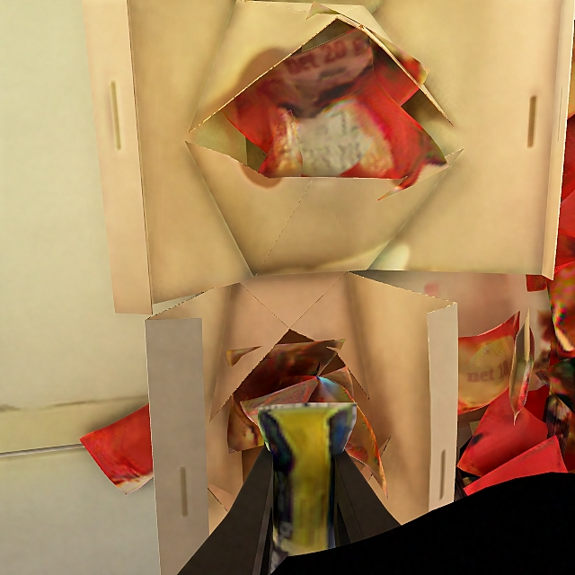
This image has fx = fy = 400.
Work out how much farther point (493, 269) lies from the camera than point (564, 493) does.
Answer:
Roughly 6.7 in
Can you tell how far point (135, 172) is from the camera?
Answer:
Roughly 4.9 in
Please estimate how far point (135, 172) lies from point (392, 76).
Answer:
Roughly 4.4 in
